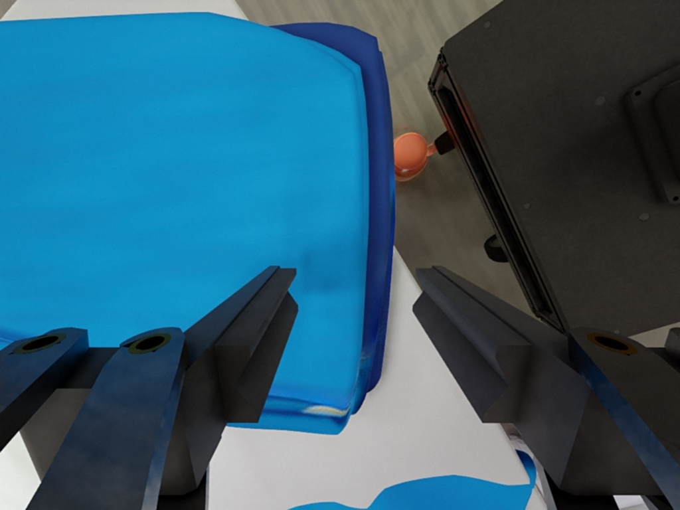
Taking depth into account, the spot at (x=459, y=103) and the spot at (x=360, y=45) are 37 cm apart.
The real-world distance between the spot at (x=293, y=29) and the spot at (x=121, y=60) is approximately 8 cm.
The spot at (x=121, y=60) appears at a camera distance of 11 cm.
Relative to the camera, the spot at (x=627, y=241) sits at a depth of 36 cm.
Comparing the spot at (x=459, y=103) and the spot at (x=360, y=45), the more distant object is the spot at (x=459, y=103).
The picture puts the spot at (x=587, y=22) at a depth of 32 cm.
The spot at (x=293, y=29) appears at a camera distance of 11 cm.
